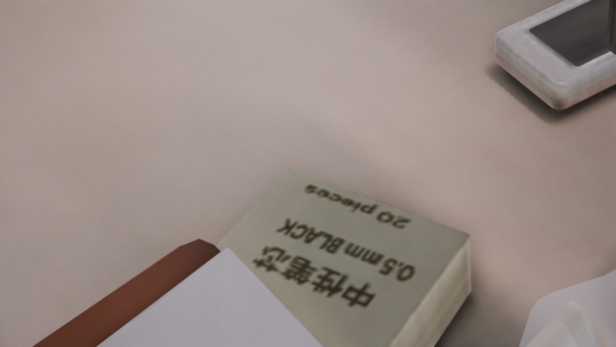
pixel (556, 45) depth from viewpoint - 457 mm
camera-to-pixel (156, 285) distance - 289 mm
pixel (495, 49) camera depth - 471 mm
pixel (287, 231) or pixel (178, 279) farther away - pixel (287, 231)
